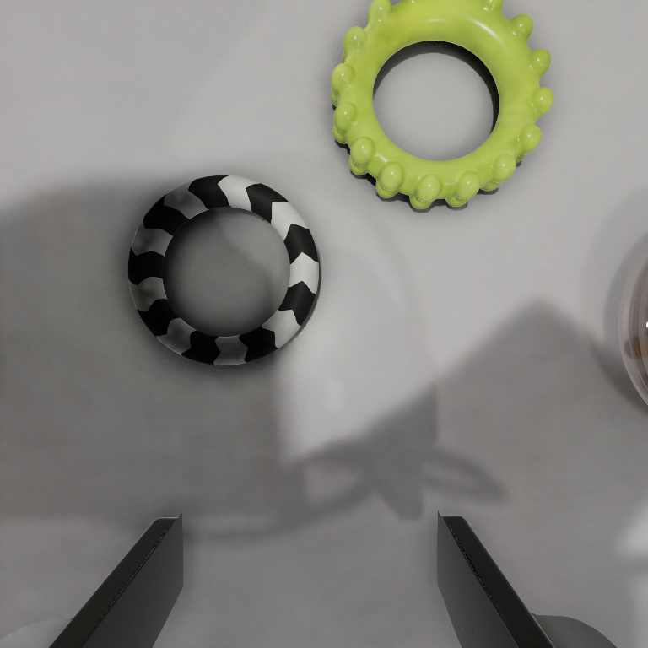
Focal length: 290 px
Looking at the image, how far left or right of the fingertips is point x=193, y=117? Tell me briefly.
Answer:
It's 4.1 cm to the left.
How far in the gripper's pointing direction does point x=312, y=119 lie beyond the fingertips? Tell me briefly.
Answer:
Roughly 0.9 cm ahead of the tips.
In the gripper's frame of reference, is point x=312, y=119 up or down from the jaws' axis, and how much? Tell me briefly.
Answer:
Roughly 13.5 cm up.
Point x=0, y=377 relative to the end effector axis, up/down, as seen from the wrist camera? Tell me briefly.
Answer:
Target offset 4.7 cm up.
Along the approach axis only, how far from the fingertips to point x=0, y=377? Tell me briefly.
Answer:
0.8 cm.
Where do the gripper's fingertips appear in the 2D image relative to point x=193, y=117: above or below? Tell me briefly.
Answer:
In the 2D image, the gripper's fingertips are below point x=193, y=117.
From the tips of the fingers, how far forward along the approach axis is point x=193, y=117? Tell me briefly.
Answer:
0.9 cm from the fingertips.
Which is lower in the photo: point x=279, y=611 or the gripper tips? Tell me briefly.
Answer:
In the photo, point x=279, y=611 appears lower than the gripper tips.
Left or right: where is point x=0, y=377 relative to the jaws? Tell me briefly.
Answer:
Left, judging by the image.
